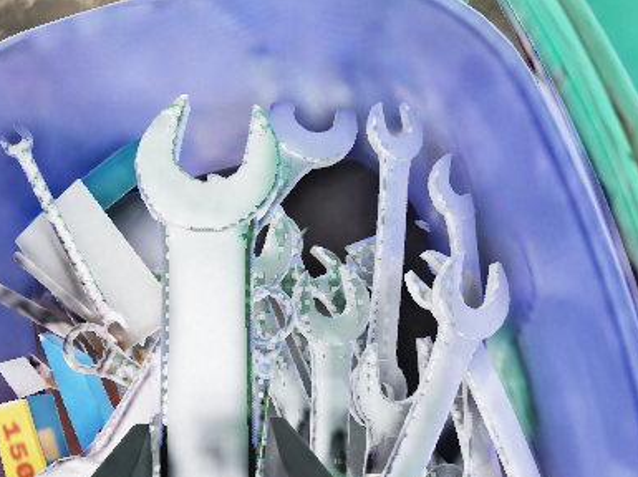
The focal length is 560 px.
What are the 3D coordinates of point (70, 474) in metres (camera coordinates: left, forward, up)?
(0.075, 0.152, -0.074)

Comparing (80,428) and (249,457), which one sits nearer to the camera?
(249,457)

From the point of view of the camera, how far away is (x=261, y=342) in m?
0.17

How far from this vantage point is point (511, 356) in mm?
202

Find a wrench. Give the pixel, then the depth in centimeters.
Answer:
(454, 353), 18.6 centimeters

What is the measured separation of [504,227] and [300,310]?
7.8 centimetres

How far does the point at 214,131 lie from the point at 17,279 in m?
0.11

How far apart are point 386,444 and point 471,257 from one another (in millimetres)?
75

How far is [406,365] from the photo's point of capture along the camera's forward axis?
0.719 ft

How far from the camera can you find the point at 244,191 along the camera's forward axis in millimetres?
121

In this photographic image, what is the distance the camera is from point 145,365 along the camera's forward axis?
0.17 m

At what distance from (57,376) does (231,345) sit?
10.2 cm

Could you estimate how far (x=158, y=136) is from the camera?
12.2cm

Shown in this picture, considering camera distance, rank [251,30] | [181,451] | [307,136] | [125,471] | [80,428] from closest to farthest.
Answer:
1. [125,471]
2. [181,451]
3. [80,428]
4. [251,30]
5. [307,136]

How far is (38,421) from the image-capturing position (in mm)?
172

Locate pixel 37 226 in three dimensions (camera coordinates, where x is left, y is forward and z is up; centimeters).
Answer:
(10.0, 18.4, 0.5)

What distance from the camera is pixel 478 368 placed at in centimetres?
19.2

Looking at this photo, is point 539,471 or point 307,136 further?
point 307,136
